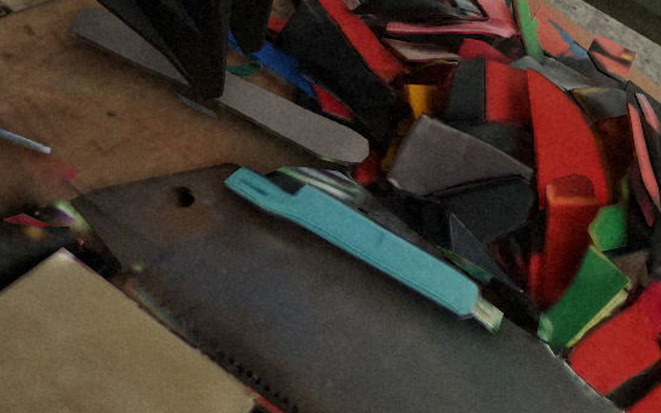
Is the beige square block @ (95, 378) at a shallower depth than the large red offcut @ (562, 149)? Reply YES or NO.
YES.

nearer the camera? the spot at pixel (109, 393) or the spot at pixel (637, 309)
Tell me briefly.
Going with the spot at pixel (109, 393).

Is the separation between the light blue utility knife @ (465, 302) and the camera under 0.5 meters? Reply YES or NO.
YES.

Depth estimate for the spot at pixel (285, 357), please. (Unit: m) Tell me briefly.
Roughly 0.20 meters.

How far into the scene is the spot at pixel (108, 41), counting from the camera? (Unit: m) Tell me briefly.
0.26 meters from the camera.

